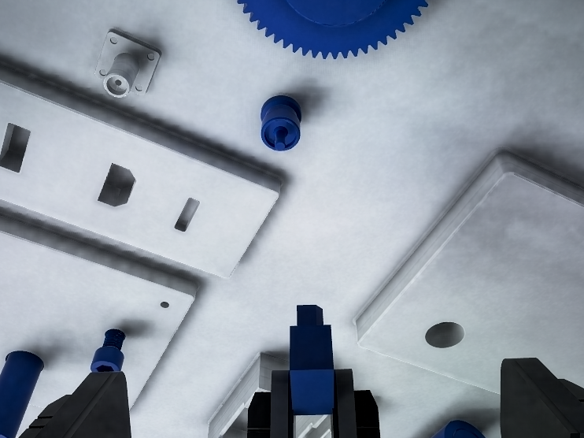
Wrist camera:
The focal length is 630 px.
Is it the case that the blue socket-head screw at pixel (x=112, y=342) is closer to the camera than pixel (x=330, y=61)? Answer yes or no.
No.
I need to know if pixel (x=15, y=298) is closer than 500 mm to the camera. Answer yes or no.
Yes.
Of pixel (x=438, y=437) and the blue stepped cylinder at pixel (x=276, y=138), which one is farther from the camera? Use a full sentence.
Out of the blue stepped cylinder at pixel (x=276, y=138) and pixel (x=438, y=437), the one further from the camera is pixel (x=438, y=437).
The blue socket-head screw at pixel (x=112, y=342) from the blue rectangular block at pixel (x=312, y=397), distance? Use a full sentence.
From the blue socket-head screw at pixel (x=112, y=342) to the blue rectangular block at pixel (x=312, y=397) it is 127 mm.
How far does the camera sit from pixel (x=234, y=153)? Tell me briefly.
The scene depth at pixel (x=234, y=153) is 229 mm.
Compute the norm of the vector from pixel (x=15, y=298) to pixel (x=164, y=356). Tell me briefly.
The distance separating pixel (x=15, y=298) and pixel (x=164, y=356) is roughly 74 mm.
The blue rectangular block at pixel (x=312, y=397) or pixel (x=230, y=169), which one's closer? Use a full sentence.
Of pixel (x=230, y=169) and the blue rectangular block at pixel (x=312, y=397), nearest the camera position is the blue rectangular block at pixel (x=312, y=397).
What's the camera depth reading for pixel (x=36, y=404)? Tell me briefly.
Looking through the camera, pixel (x=36, y=404) is about 313 mm away.
